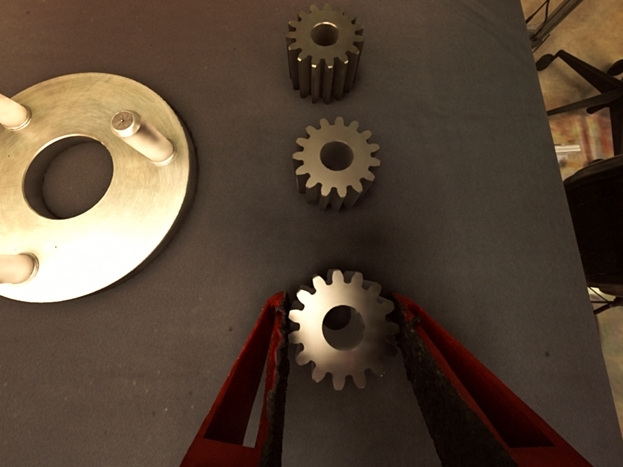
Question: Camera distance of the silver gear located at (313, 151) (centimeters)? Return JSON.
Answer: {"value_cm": 9.8}

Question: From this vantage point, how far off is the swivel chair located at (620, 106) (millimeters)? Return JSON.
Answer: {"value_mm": 989}

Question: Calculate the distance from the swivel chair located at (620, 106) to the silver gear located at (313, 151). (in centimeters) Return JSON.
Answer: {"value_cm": 177.3}

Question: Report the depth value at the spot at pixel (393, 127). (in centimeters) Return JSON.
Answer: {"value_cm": 12.9}

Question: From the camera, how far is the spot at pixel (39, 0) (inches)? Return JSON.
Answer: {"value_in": 5.7}

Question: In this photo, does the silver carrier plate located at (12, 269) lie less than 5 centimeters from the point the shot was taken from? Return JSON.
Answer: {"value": false}

